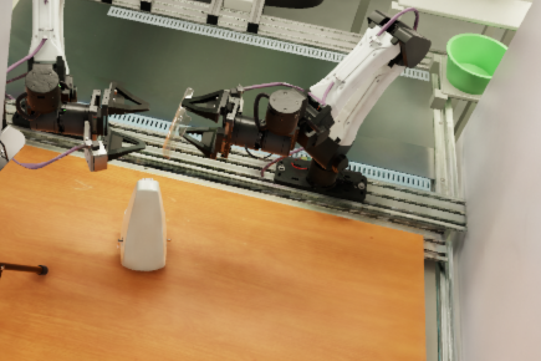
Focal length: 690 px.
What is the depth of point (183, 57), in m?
1.799
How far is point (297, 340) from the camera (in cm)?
128.0
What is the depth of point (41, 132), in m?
1.577
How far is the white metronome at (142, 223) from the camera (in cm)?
133.3
